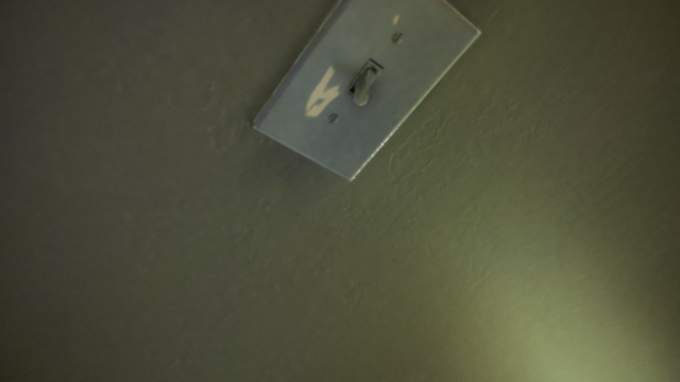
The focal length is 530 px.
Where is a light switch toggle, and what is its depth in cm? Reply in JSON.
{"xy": [359, 90], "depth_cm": 30.9}
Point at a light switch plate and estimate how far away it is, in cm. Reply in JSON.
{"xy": [350, 42], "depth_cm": 29.8}
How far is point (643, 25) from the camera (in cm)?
33.5
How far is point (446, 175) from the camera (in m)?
0.374
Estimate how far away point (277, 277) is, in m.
0.400
